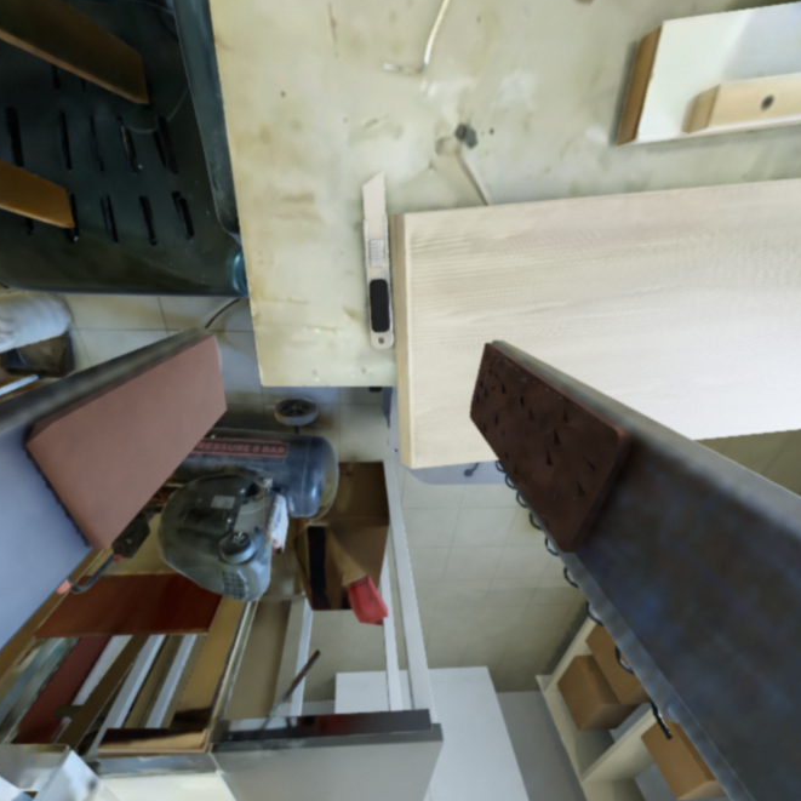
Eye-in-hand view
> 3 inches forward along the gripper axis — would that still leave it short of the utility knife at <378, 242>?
yes
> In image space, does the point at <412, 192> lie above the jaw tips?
yes
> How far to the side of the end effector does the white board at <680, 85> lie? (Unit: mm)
right by 241 millimetres
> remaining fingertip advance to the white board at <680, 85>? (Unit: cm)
18.7 centimetres
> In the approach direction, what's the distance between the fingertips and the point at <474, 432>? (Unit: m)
0.193 metres
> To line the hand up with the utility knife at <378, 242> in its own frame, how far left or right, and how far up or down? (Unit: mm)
right by 20 millimetres, then up by 45 millimetres
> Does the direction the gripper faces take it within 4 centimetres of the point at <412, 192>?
no
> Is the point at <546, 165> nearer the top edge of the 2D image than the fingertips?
yes
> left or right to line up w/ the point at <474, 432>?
right
